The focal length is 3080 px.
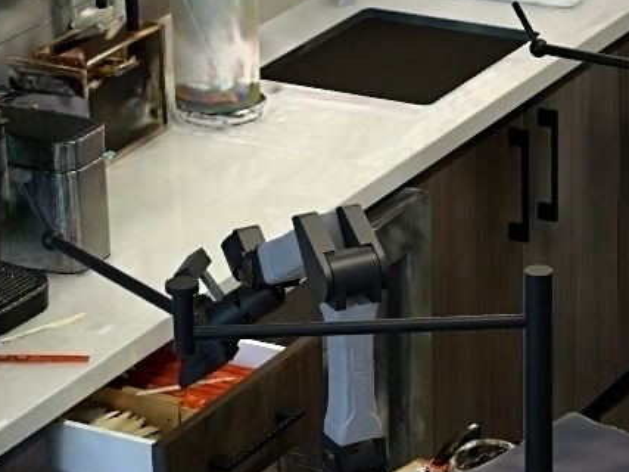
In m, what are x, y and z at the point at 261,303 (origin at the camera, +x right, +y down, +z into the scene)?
(-0.074, 0.093, 4.264)

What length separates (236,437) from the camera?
4437mm

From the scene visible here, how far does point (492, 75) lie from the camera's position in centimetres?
553.7

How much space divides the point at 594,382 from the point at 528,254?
47.8 cm

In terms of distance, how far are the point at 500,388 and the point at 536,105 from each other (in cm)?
52.7

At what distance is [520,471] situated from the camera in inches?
153.87

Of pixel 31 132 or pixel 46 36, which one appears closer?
pixel 31 132

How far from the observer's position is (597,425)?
4.03 metres

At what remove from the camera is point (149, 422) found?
14.854 ft

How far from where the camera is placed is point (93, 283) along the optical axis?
4.69 m

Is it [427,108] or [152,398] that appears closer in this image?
[152,398]

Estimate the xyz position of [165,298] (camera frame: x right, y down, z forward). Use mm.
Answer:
(-165, 70, 3418)

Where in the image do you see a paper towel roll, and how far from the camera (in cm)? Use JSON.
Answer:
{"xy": [212, 11], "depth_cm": 524.7}

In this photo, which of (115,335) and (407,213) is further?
(407,213)

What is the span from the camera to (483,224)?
216.64 inches

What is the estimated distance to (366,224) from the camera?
401.4 centimetres

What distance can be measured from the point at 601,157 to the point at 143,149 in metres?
1.08

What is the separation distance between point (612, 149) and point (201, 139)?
1022 mm
